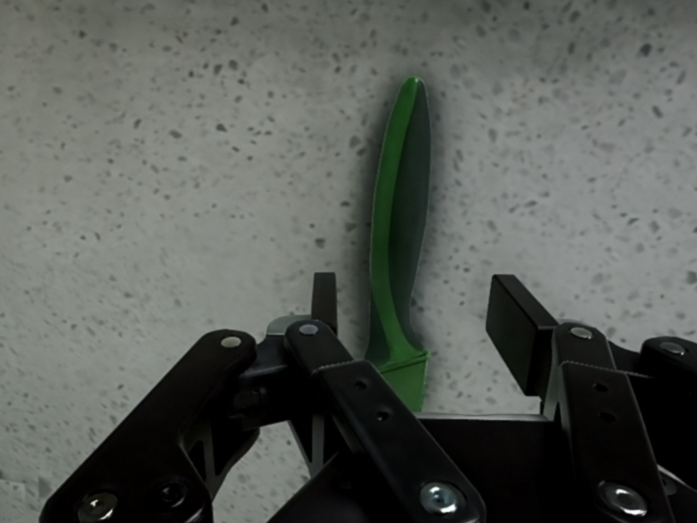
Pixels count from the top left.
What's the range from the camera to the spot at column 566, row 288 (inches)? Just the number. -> 8
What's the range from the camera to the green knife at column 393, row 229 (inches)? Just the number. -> 7
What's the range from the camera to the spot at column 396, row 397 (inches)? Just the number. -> 4
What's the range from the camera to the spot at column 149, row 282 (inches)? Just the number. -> 9
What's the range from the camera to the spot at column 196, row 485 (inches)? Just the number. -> 3
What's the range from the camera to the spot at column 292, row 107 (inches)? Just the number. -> 8
